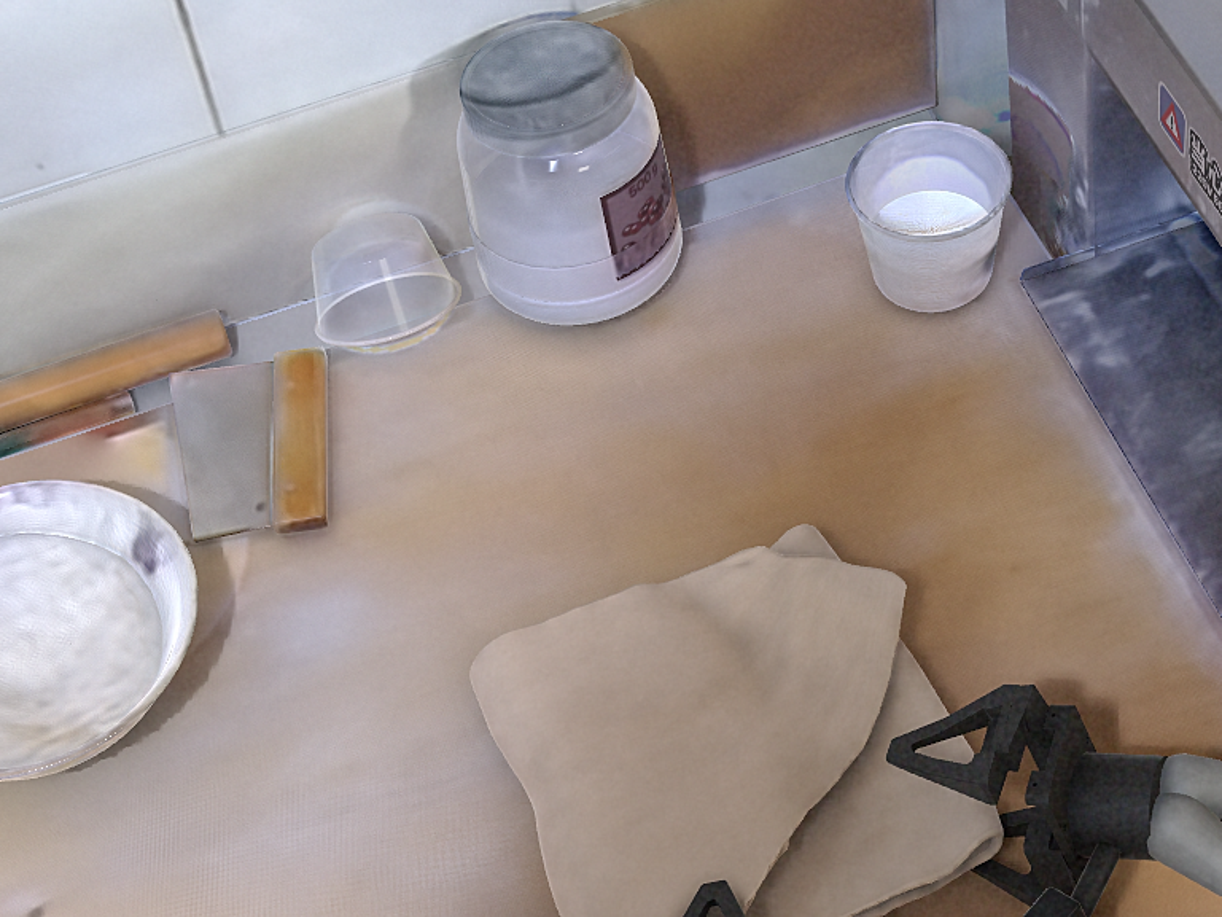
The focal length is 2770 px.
Quick one: is the dough scraper under 0.2 metres wide? Yes or no?
=> yes
Quick one: is the clear plastic cup seen at (358, 261) under 0.13 metres wide? Yes or no?
=> yes
what is distance of the clear plastic cup seen at (358, 261) to the camera
=> around 1.88 metres
Length of the straight line joining the clear plastic cup seen at (358, 261) and the plastic jar seen at (618, 217)?
=> around 0.19 metres
Between the dough scraper seen at (244, 441) and the white bowl seen at (81, 500), how far is it?
=> around 0.14 metres
